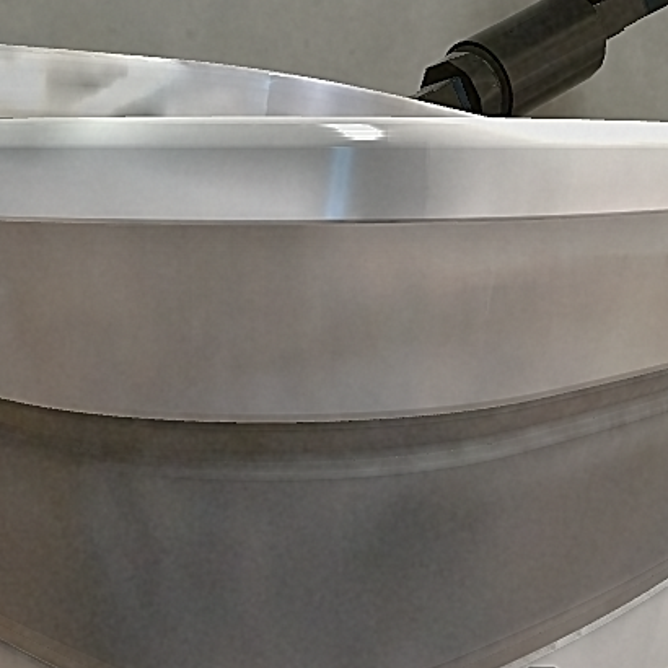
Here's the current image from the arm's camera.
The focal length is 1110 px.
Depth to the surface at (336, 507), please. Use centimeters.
Roughly 15.6 cm.
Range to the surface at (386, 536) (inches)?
Looks like 6.3 in.
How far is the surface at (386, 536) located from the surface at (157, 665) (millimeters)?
Looks like 42 mm.
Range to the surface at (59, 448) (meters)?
Approximately 0.163 m.
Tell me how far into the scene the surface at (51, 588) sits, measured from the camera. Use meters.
Roughly 0.177 m.
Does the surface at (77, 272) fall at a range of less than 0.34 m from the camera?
Yes
